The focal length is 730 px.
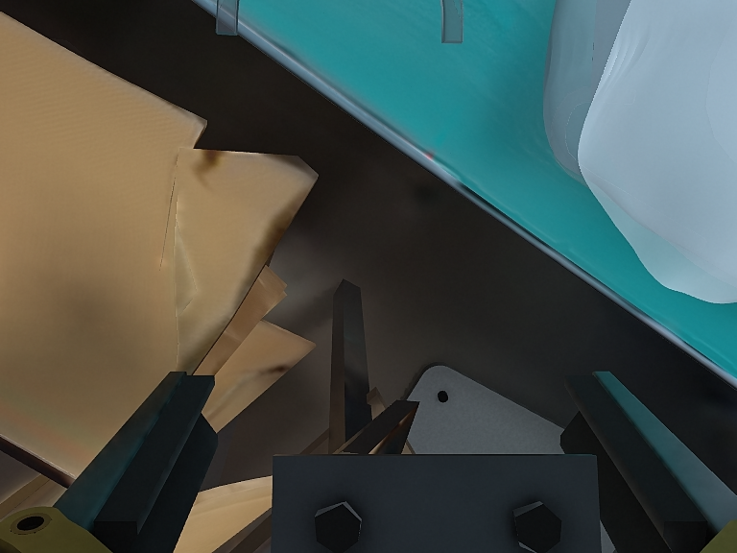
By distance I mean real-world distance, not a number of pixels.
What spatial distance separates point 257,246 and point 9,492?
244 millimetres

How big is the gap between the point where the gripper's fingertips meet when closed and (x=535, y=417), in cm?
99.5

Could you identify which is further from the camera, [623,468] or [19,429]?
[19,429]

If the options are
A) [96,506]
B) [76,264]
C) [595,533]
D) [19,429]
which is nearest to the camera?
[595,533]

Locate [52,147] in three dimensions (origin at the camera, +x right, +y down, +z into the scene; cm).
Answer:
(-16.9, -6.9, 39.4)

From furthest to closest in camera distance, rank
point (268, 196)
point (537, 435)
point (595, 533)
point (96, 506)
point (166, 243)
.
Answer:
point (537, 435) → point (268, 196) → point (166, 243) → point (96, 506) → point (595, 533)

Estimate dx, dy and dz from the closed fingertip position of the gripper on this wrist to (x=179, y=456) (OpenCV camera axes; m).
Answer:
(-0.050, 0.011, -0.041)

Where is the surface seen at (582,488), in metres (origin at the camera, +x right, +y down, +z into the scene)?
(0.018, 0.018, 0.061)

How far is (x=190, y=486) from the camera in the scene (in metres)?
0.170

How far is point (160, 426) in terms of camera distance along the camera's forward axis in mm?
164

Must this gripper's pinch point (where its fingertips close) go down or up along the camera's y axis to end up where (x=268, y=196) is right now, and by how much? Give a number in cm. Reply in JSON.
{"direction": "up", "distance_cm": 7.7}

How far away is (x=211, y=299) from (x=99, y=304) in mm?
52

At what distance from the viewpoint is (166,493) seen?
0.159 meters

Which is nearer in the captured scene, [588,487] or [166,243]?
[588,487]

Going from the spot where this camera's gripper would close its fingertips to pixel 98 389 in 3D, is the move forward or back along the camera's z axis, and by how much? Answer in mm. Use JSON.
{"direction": "forward", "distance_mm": 104}

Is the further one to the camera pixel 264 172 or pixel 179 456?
pixel 264 172

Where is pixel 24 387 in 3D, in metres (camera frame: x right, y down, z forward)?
(-0.145, 0.047, 0.310)

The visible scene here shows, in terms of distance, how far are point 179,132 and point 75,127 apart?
58 millimetres

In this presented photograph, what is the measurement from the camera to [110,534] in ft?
0.422

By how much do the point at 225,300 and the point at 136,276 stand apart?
4.4 cm

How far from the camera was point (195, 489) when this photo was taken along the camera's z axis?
0.562ft

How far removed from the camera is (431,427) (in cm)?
115.3

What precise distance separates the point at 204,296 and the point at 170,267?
0.074 feet

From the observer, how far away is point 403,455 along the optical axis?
62mm

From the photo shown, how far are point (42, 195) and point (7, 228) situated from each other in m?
0.027

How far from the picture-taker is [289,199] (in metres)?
0.423

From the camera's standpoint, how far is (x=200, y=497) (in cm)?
36.4
